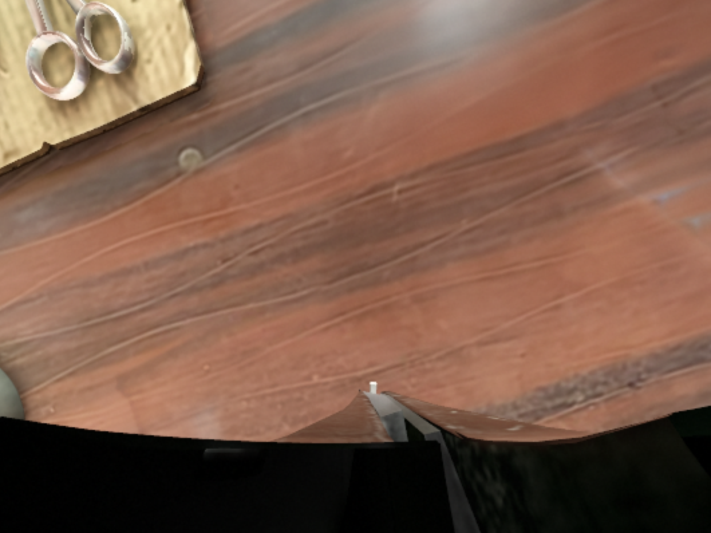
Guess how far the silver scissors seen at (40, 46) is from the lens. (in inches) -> 4.4
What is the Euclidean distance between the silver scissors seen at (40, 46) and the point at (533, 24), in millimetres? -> 209
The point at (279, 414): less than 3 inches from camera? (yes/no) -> no
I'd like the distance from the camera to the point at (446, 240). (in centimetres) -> 11.9
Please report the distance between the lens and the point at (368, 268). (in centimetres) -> 12.1
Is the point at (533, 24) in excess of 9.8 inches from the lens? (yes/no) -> no
